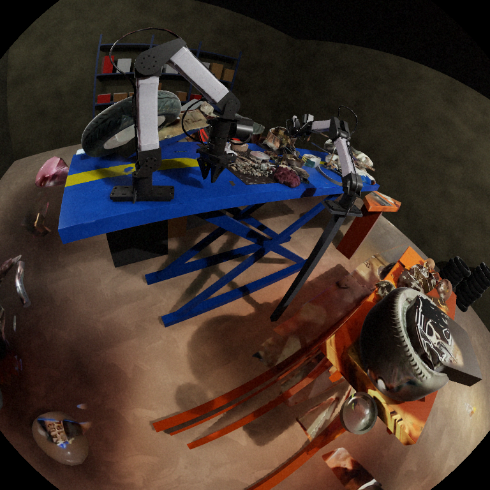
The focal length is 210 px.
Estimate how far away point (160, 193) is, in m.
0.58
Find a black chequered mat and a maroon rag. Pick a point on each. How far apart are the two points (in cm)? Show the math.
Black chequered mat: pixel (256, 180), depth ≈ 84.0 cm
Maroon rag: pixel (284, 178), depth ≈ 86.6 cm
Difference in the image plane ≈ 12.4 cm
Depth difference = 86.6 - 84.0 = 2.6 cm
Straight-line distance = √(difference in the image plane² + depth difference²) = √(12.4² + 2.6²) = 12.7 cm
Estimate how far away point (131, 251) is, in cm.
146.0
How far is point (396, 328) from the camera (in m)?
0.49
